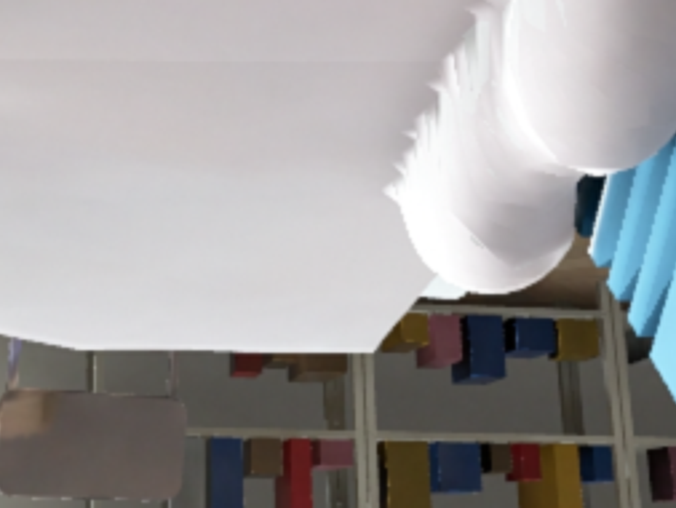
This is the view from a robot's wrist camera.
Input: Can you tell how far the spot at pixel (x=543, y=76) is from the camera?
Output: 7.0 cm.
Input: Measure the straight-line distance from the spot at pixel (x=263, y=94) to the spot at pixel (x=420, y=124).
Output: 1.3 cm.
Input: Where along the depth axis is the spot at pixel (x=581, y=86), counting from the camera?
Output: 6.8 cm.
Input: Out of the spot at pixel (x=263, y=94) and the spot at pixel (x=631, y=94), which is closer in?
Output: The spot at pixel (x=631, y=94).
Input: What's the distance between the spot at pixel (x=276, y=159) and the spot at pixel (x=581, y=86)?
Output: 3.8 cm.
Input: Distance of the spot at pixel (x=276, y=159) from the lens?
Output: 10.1 cm.
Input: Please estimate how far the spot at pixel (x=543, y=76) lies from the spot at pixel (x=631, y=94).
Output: 0.6 cm.
